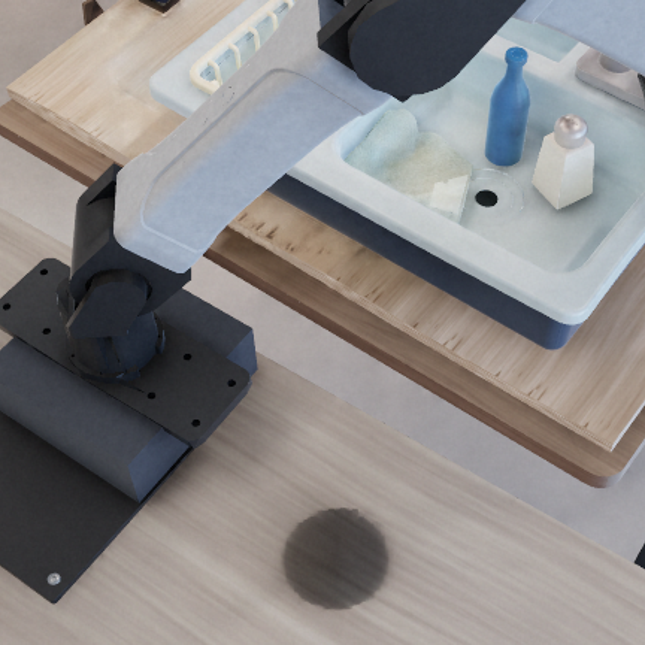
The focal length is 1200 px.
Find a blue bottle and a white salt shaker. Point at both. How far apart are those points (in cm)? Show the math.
Blue bottle: at (514, 90), depth ≈ 92.4 cm
White salt shaker: at (575, 164), depth ≈ 92.6 cm
Difference across the image ≈ 7.4 cm
Depth difference = 92.6 - 92.4 = 0.2 cm
Total distance = √(difference across the image² + depth difference²) = √(7.4² + 0.2²) = 7.4 cm
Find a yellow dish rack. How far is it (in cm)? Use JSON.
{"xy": [250, 23], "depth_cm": 100.0}
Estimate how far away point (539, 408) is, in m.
0.89
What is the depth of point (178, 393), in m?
0.85
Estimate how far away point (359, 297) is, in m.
0.95
